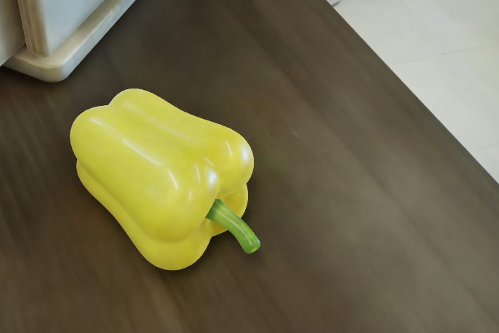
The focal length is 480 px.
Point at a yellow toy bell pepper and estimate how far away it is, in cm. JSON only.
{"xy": [204, 194], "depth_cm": 13.9}
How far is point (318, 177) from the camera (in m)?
0.207
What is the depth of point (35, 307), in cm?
14.8
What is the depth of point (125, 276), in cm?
16.0
